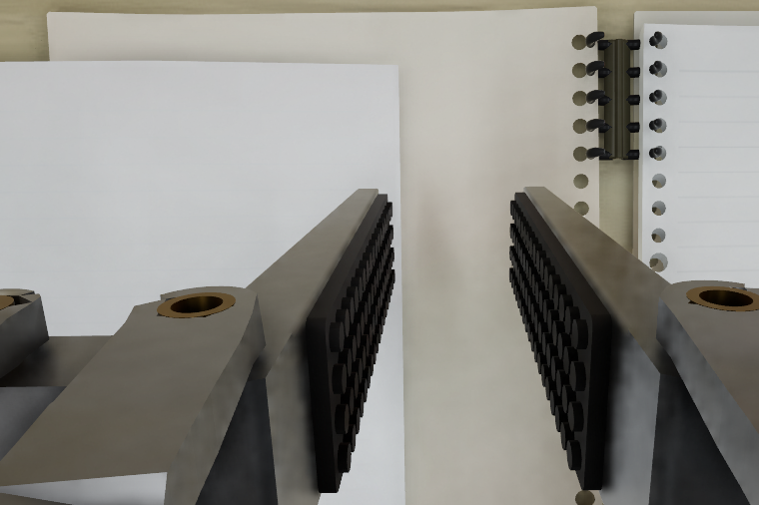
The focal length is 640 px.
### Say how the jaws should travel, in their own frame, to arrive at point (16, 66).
left 141 mm / up 36 mm / forward 89 mm

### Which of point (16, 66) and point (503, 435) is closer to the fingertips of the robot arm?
point (503, 435)

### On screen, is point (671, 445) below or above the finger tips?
below

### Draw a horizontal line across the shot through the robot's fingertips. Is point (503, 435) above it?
no

